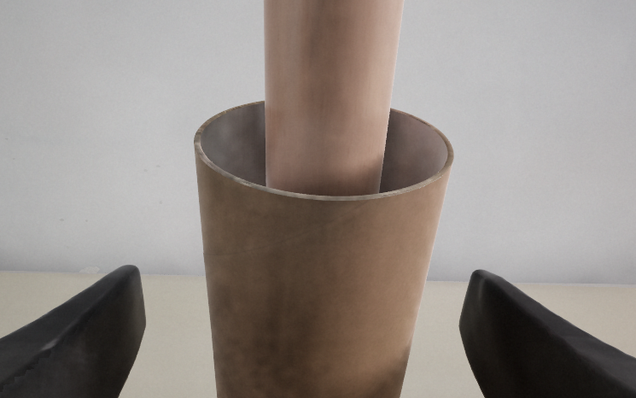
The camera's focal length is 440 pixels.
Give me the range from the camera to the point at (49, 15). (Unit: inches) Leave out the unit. 13
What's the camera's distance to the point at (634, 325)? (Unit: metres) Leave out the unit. 0.42
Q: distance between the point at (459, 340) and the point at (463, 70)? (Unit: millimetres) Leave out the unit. 236
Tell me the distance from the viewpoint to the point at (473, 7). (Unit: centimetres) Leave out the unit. 34
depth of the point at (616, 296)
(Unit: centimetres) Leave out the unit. 46
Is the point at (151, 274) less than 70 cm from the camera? yes
